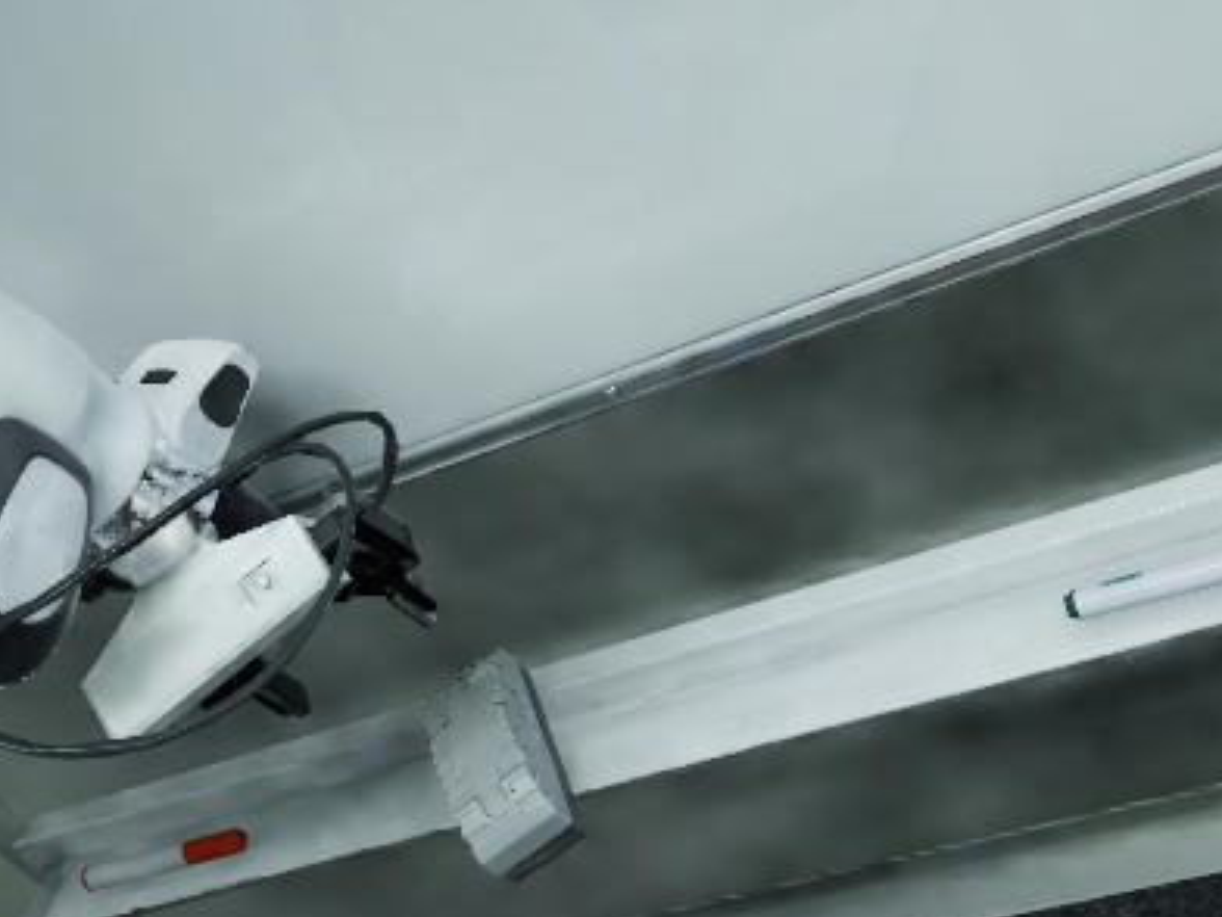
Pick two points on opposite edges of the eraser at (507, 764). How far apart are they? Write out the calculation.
Physical span: about 7.3 cm
Edge pixels: (442, 789), (557, 747)
Apparent span = sqrt((557 - 442)^2 + (789 - 747)^2) = 122 px
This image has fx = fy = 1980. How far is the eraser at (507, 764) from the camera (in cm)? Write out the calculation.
Depth = focal length * physical span / apparent span = 1980 * 7.3 / 122 = 118.5 cm
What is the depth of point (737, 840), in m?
1.786
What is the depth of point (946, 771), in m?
1.683
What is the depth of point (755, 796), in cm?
173.9
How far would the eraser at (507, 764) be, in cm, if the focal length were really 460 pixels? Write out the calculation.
Depth = focal length * physical span / apparent span = 460 * 7.3 / 122 = 27.5 cm
